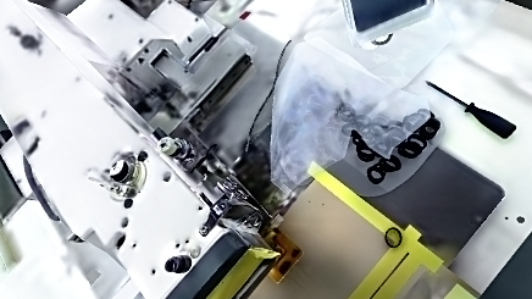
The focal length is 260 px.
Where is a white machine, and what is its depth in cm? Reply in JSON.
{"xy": [178, 232], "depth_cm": 28.1}
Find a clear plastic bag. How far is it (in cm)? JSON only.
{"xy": [345, 99], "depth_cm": 50.3}
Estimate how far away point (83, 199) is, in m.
0.324
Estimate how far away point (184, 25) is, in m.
0.679
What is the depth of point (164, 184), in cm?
30.4
